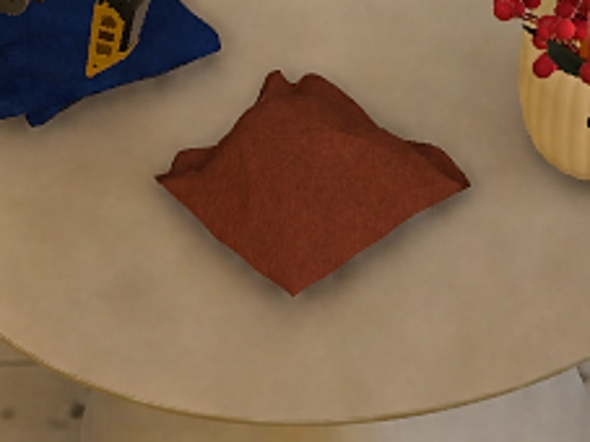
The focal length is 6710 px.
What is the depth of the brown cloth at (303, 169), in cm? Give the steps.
True span ≈ 12.2 cm
Edges: (245, 111), (375, 241)
Apparent span = √((375 − 245)² + (241 − 111)²) = 184 px
Depth = focal length × true span / apparent span = 6710 × 12.2 / 184 = 444.9 cm
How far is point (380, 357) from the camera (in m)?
4.360
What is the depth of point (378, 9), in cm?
450.3
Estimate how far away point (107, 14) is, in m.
4.331
